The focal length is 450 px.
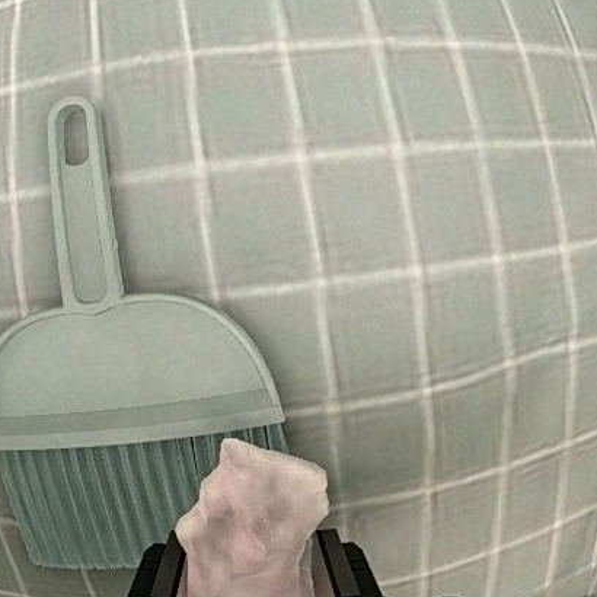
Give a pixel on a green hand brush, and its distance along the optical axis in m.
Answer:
(77, 389), 0.150 m

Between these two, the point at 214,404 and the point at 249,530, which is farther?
the point at 214,404

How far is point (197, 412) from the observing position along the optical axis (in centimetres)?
15.2

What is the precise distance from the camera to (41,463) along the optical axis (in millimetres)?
148

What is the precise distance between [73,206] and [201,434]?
0.314 ft

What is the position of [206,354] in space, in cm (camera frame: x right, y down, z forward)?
(-3.2, 2.0, 15.5)

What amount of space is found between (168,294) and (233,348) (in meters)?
0.030

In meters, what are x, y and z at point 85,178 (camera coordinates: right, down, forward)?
(-0.078, -0.043, 0.146)

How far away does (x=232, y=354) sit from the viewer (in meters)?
0.156

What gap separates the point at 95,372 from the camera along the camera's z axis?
0.150 meters

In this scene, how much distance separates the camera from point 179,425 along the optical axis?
5.92 inches

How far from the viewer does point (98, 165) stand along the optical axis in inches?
5.65

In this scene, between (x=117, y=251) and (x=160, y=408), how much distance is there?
6.0 cm

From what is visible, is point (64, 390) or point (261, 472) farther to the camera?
point (64, 390)

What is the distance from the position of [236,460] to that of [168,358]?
0.183 feet

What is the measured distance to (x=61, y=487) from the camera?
150 mm

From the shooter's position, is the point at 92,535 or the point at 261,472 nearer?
the point at 261,472

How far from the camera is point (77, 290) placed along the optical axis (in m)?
0.149

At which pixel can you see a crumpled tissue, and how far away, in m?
(219, 539), 0.112 m
